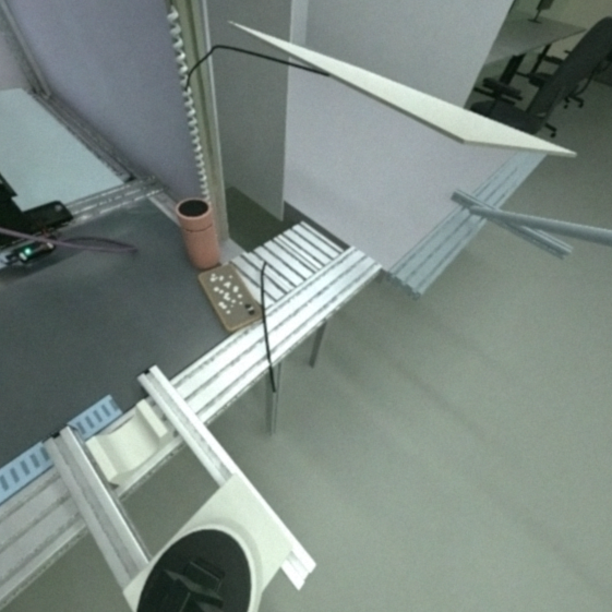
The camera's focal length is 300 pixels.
distant one of the small pink flask located at (205, 240), the point at (381, 32): the point at (381, 32)
distant one of the point at (155, 263), the point at (194, 375): the point at (155, 263)
distant one of the point at (432, 212), the phone located at (238, 306): the point at (432, 212)
distant one of the point at (42, 304), the point at (215, 111): the point at (42, 304)
the point at (61, 351) depth: 49.8 cm
3D distance between the phone located at (238, 306) and the point at (155, 263): 20.9 cm
